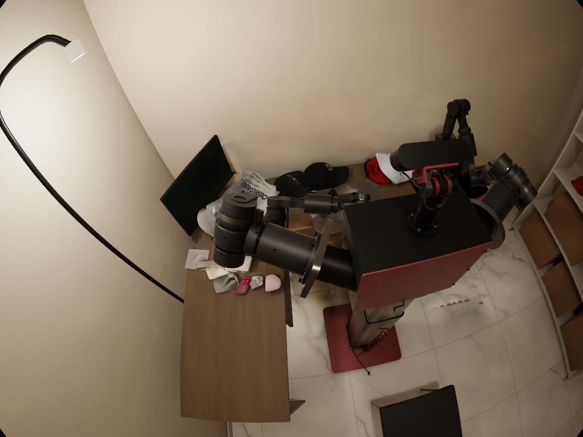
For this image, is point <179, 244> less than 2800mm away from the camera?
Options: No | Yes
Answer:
Yes
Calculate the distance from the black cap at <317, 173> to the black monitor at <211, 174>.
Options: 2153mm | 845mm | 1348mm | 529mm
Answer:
529mm
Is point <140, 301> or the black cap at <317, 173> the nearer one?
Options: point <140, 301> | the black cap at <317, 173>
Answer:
point <140, 301>
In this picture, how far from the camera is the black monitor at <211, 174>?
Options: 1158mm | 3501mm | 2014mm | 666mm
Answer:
1158mm
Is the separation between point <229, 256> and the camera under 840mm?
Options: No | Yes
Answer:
Yes
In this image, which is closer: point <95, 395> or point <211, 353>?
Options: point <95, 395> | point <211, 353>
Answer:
point <95, 395>
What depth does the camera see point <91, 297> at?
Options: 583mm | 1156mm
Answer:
583mm
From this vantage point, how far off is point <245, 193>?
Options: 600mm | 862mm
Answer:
600mm
